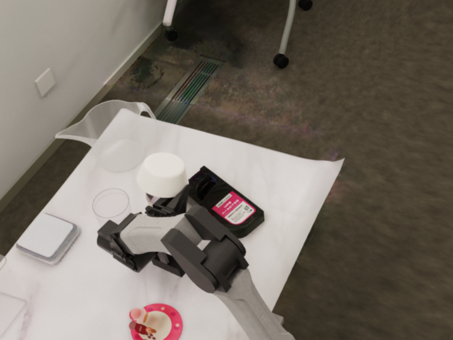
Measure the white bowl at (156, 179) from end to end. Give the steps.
Physical span ≈ 10.5 cm
Opposite edges: (141, 165), (186, 184)
Span in the image = sqrt((186 - 141)^2 + (184 - 165)^2) = 49 px
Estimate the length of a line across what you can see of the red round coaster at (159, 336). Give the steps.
Physical span ≈ 11.2 cm
Opposite edges: (131, 333), (182, 321)
Span in the image = sqrt((182 - 131)^2 + (333 - 321)^2) = 52 px
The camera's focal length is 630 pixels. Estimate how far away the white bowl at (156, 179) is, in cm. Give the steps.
Depth = focal length * physical span / span in the image = 630 * 10.5 / 49 = 135.0 cm
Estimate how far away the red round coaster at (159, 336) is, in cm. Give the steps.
Depth = focal length * physical span / span in the image = 630 * 11.2 / 52 = 135.7 cm
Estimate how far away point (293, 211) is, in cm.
155.4
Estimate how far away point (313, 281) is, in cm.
222.6
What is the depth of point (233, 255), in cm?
106.6
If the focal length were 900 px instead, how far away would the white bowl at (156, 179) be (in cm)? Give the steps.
Depth = focal length * physical span / span in the image = 900 * 10.5 / 49 = 192.9 cm
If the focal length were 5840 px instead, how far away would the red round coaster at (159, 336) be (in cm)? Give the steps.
Depth = focal length * physical span / span in the image = 5840 * 11.2 / 52 = 1257.8 cm
